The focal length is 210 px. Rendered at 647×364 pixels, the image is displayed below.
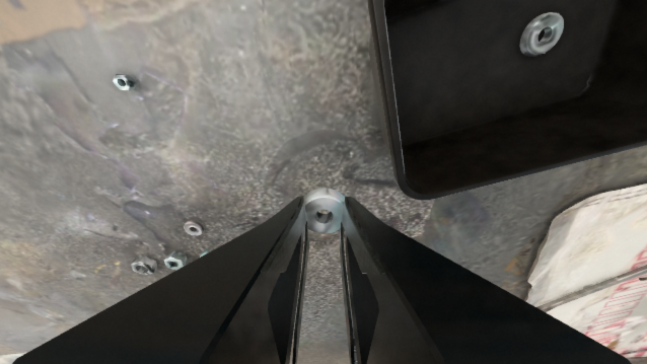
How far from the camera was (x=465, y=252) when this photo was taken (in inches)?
10.12

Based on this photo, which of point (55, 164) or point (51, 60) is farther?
point (55, 164)

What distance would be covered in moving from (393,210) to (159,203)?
0.750 feet

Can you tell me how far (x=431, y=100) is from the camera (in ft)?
0.515

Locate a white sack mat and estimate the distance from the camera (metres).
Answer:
(582, 258), 0.261 metres

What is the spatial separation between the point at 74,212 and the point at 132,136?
0.120m

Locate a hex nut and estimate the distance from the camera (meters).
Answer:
(137, 266), 0.244 meters

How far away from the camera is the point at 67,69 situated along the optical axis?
0.482 feet

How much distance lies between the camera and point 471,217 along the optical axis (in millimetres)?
226

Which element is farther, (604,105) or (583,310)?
(583,310)

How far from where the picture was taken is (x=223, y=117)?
0.163 meters

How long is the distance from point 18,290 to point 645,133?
2.018 ft

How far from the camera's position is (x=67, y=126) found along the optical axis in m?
0.166

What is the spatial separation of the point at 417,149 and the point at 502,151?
0.169 feet

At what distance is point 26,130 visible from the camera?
0.168 metres

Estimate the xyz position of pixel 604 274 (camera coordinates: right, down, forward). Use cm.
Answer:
(37.2, 12.1, 28.3)

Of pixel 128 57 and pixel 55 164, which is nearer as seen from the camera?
pixel 128 57

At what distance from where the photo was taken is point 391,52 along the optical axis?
0.141m

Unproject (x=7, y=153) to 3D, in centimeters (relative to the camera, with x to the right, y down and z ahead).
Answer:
(-26.2, -2.4, 17.8)
